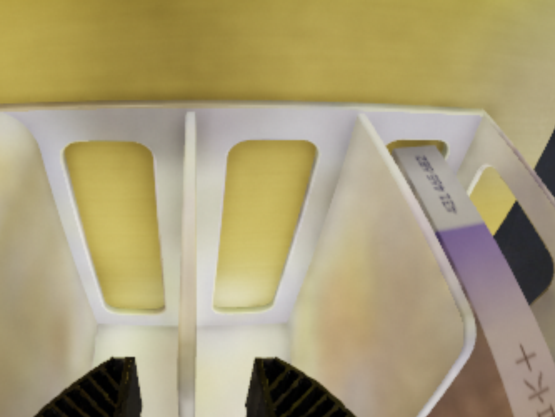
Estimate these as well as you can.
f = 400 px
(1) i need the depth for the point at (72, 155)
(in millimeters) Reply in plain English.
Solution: The depth of the point at (72, 155) is 191 mm.
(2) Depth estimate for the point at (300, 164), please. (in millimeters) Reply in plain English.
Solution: The distance from the camera to the point at (300, 164) is 222 mm.
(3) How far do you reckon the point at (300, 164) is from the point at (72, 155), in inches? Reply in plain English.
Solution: The point at (72, 155) lies at a distance from the point at (300, 164) of about 5 in.
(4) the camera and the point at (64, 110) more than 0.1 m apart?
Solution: yep
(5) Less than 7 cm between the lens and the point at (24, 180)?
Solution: nope
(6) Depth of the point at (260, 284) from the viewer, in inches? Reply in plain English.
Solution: The distance from the camera to the point at (260, 284) is 12 in.
